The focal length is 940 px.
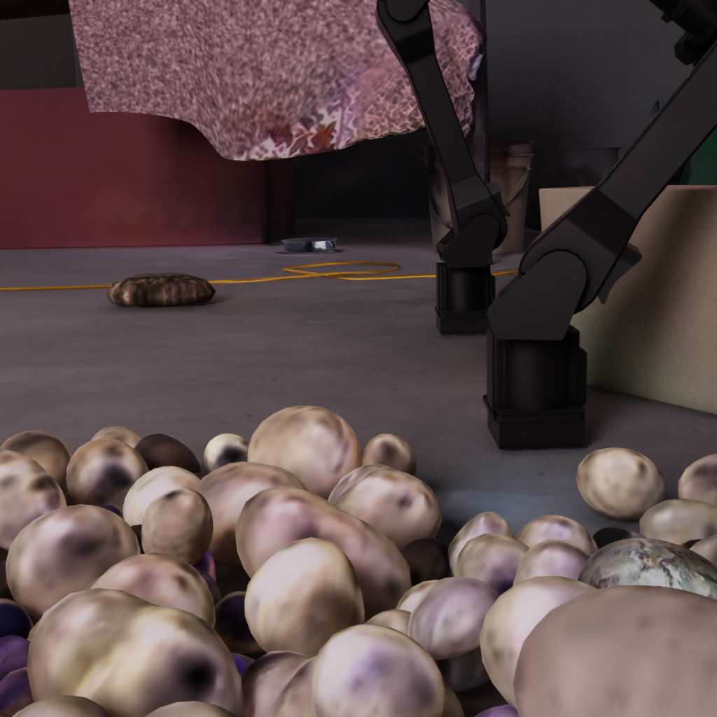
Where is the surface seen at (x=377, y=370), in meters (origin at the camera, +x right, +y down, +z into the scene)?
(0.019, 0.012, 0.948)

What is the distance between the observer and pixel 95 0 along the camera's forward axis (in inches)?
77.37

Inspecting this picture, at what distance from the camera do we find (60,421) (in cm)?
78.3

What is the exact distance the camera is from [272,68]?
1858 millimetres

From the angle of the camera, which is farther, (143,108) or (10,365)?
(143,108)

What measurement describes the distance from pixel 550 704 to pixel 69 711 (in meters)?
0.141

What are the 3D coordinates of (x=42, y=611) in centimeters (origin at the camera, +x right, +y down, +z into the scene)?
(-13.7, 10.9, 40.6)

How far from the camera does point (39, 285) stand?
5.681ft

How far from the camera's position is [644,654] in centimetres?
19.0

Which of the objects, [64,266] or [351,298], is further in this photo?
[64,266]

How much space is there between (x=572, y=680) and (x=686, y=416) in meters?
0.599

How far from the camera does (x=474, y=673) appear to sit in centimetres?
35.2

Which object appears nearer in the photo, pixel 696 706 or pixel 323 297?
pixel 696 706

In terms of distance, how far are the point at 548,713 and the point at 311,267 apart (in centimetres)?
174.8

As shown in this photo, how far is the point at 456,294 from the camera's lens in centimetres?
111.5

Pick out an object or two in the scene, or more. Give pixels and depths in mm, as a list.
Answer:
- shiny shallow steel dish (294, 243): 2248 mm

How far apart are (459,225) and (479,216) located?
0.086ft

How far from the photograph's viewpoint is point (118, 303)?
1.412 m
